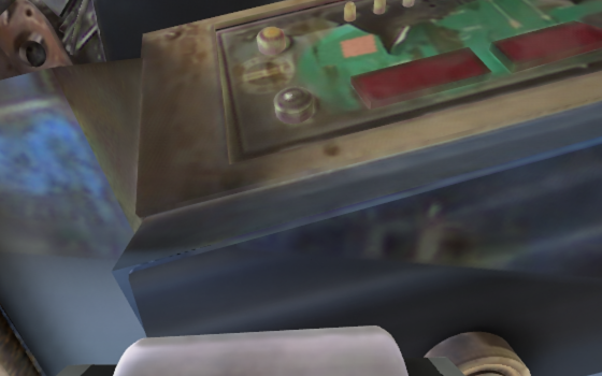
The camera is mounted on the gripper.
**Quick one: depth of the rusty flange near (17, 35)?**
It's about 29.0 centimeters away.

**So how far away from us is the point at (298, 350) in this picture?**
That's 7.0 centimeters.

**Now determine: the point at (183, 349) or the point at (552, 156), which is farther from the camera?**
The point at (552, 156), I'd say.

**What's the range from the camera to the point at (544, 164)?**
Roughly 9.8 centimeters.

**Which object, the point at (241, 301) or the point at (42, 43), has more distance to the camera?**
The point at (42, 43) lies farther out.

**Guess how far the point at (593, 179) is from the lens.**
Approximately 10.1 centimeters.

